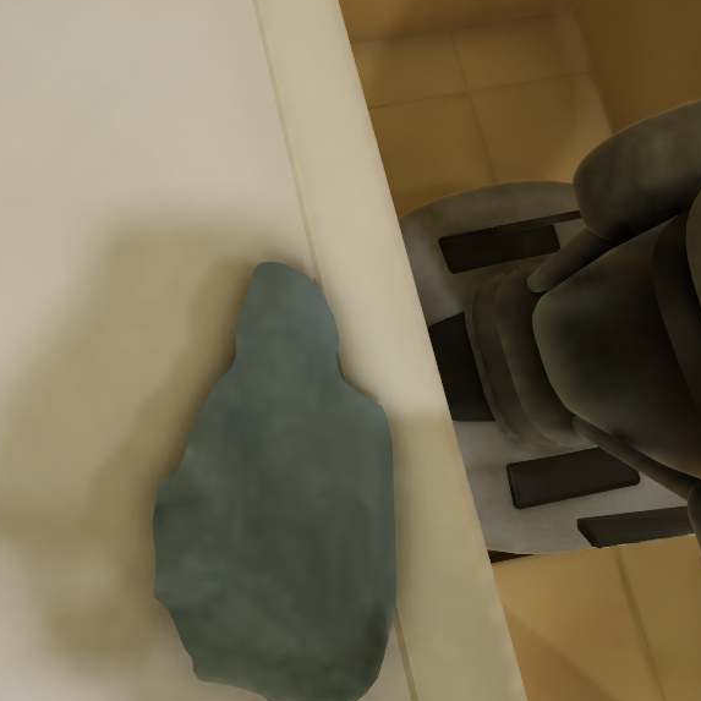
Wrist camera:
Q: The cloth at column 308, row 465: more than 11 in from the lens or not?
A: No.
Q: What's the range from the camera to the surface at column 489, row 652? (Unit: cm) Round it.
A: 17 cm or so.
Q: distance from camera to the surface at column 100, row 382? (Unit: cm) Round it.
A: Estimated at 15 cm.
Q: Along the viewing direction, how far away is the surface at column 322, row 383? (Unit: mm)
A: Approximately 149 mm.
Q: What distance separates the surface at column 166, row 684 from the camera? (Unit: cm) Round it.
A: Depth: 15 cm.
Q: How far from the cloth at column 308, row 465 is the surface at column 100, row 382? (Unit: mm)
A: About 73 mm apart.
